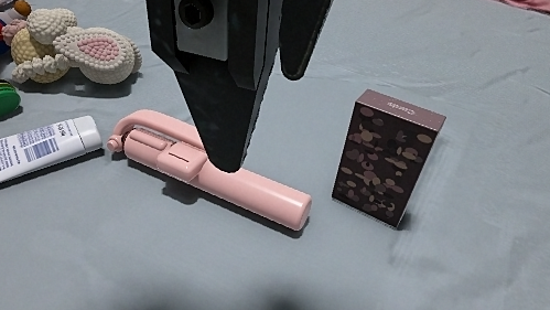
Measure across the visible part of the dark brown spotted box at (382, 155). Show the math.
Physical size ≈ 5.5 cm
Endpoints: (346, 139), (421, 172)
Size in the image = √((421 - 346)² + (172 - 139)²) = 82 px
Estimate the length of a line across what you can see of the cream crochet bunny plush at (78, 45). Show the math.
Physical size ≈ 13.1 cm
Endpoints: (6, 44), (137, 46)
Size in the image = √((137 - 6)² + (46 - 44)²) = 131 px
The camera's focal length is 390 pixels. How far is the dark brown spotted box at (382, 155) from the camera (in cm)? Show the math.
Distance = focal length × physical size / size in the image = 390 × 5.5 / 82 = 26.2 cm
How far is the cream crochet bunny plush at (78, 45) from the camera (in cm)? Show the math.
Distance = focal length × physical size / size in the image = 390 × 13.1 / 131 = 39.0 cm
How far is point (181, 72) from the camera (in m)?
0.077
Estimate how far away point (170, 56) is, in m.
0.071
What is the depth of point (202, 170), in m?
0.287
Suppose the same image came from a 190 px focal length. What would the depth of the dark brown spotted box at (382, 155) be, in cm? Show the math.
Distance = focal length × physical size / size in the image = 190 × 5.5 / 82 = 12.7 cm
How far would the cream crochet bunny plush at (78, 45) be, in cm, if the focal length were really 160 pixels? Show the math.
Distance = focal length × physical size / size in the image = 160 × 13.1 / 131 = 16.0 cm
